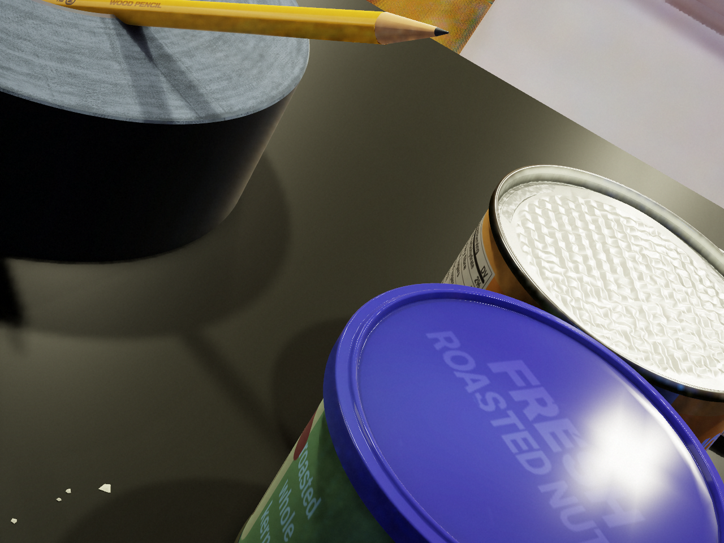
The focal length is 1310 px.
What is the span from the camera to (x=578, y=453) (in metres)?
0.259

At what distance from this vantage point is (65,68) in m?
0.312

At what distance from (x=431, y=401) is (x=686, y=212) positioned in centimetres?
30.4

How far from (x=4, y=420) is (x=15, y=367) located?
0.017 m

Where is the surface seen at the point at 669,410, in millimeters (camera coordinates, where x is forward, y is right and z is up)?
(283, 66, -30)

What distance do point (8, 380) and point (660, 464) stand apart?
0.144 meters

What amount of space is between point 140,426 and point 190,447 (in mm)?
13

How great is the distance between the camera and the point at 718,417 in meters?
0.315

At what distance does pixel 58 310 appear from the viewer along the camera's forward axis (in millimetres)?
321

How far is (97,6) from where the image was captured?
1.117ft

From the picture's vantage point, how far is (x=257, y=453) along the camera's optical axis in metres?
0.314

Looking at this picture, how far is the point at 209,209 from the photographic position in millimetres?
358

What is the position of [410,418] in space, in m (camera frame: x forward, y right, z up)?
(0.244, 0.009, -0.027)

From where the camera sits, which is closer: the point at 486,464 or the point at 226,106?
the point at 486,464

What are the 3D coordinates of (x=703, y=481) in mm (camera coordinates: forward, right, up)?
(271, 71, -43)

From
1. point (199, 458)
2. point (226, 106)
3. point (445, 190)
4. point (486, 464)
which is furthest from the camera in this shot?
point (445, 190)

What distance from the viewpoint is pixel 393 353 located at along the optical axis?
25.7cm

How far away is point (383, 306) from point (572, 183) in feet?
0.376

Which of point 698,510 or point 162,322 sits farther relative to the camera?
point 162,322

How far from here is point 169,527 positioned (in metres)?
0.285

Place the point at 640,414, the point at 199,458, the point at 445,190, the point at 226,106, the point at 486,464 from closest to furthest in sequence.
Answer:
the point at 486,464 → the point at 640,414 → the point at 199,458 → the point at 226,106 → the point at 445,190

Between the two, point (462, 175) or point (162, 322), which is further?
point (462, 175)

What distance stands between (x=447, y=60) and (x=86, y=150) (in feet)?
0.824
